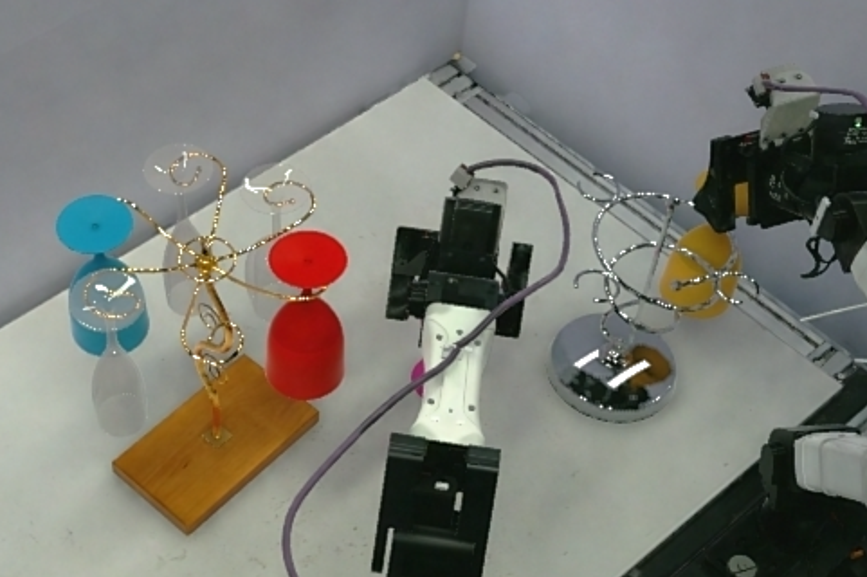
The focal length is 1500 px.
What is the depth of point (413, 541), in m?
1.228
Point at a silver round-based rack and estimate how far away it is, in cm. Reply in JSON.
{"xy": [622, 350], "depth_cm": 173.0}
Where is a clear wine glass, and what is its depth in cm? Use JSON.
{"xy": [125, 381], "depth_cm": 148.6}
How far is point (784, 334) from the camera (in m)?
1.829
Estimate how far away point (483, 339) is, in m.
1.335
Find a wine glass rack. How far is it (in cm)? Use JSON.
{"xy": [181, 467], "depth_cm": 166.2}
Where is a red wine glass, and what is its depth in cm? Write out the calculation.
Pixel: (307, 350)
Endpoints: (267, 348), (343, 348)
Apparent size = 343 - 267 = 76 px
Physical size: about 7.6 cm
Depth = focal length * physical size / apparent size = 1500 * 7.6 / 76 = 150.0 cm
